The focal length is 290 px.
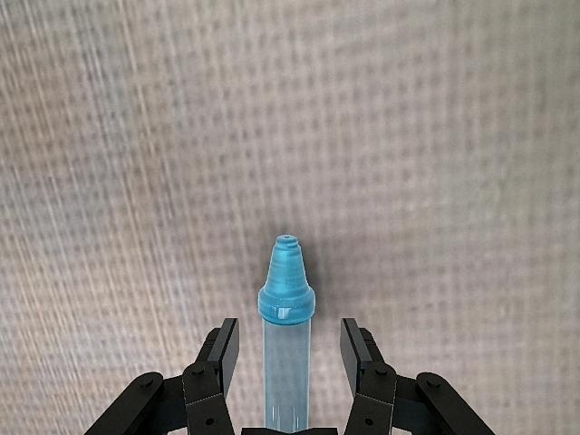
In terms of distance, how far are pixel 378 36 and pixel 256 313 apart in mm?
174

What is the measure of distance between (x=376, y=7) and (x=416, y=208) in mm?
106

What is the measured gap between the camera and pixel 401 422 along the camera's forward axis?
0.111 meters

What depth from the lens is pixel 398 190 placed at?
0.162 metres

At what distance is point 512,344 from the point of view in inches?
6.74

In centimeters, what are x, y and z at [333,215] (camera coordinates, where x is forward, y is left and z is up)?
(17.0, -2.5, 0.1)

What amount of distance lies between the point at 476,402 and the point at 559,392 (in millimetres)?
47

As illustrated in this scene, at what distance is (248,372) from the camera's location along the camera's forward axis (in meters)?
0.199

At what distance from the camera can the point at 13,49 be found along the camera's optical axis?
174mm

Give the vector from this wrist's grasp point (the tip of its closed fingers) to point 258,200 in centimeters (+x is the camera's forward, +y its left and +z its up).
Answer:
(1.4, 1.9, 7.5)

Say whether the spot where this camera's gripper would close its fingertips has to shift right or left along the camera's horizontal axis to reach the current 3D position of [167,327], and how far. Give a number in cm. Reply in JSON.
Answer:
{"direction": "left", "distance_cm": 8.5}

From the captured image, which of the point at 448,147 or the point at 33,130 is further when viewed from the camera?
the point at 33,130

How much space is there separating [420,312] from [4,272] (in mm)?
288

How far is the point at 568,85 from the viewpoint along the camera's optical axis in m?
0.142

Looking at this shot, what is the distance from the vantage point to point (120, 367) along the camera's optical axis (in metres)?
0.212

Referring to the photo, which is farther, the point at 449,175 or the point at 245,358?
the point at 245,358

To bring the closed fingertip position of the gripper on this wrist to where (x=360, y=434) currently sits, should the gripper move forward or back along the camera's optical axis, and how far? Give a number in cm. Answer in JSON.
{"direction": "back", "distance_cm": 7.5}

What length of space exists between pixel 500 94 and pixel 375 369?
5.76 inches

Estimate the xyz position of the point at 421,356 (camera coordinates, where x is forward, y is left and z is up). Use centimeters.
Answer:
(18.0, -8.2, -8.7)

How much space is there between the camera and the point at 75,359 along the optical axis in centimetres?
21.6

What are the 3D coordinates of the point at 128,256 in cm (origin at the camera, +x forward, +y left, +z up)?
(19.3, 10.8, -2.6)

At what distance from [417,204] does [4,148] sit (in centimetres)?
26.2

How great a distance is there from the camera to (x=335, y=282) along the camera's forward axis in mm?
178

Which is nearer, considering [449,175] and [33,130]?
[449,175]

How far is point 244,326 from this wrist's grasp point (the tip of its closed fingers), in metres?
0.045
